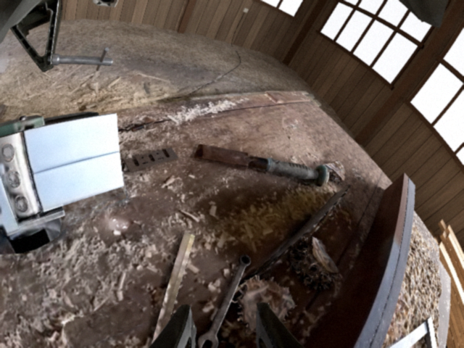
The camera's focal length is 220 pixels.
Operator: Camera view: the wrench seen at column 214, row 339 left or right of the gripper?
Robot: left
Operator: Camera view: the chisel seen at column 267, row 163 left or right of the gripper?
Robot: right
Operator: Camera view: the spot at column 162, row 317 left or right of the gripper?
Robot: left
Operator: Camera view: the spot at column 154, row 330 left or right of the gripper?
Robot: left
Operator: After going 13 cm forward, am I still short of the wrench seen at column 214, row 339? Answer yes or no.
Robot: no
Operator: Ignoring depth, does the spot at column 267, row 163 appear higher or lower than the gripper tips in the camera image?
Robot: higher
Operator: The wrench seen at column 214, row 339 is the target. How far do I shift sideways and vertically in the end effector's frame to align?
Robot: left: 0.012 m, down: 0.139 m
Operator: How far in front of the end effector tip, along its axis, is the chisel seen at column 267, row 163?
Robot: approximately 0.315 m
